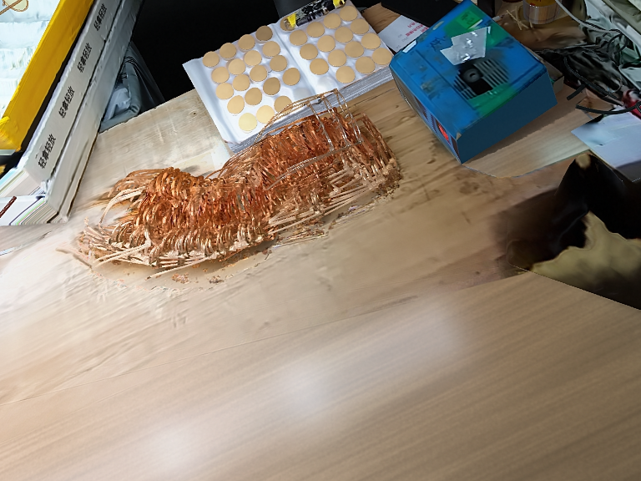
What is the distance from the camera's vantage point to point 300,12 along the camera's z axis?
54.13 inches

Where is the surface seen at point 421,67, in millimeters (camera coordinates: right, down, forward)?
(185, -316, 1171)

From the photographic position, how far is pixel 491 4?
1.302 meters

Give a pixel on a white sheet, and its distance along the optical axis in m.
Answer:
[218, 106], 1.304 m

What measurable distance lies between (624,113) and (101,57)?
1.088 meters

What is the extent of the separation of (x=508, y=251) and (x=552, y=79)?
35.5 cm

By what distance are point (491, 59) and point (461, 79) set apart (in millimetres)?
59

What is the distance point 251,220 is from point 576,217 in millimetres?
555

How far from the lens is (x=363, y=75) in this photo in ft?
4.137

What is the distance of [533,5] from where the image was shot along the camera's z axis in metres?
1.262

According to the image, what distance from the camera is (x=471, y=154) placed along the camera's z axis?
1.146 m

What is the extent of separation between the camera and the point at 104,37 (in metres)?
1.439

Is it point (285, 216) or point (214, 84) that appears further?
point (214, 84)

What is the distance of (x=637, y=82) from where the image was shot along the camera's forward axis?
3.727 ft

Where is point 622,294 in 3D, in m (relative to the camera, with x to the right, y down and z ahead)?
(0.451, 0.080, 0.958)

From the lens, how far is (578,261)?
100.0 cm

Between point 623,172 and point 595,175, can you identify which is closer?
point 595,175

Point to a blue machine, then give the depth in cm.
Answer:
[460,98], 110.9 cm

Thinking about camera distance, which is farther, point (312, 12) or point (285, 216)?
point (312, 12)
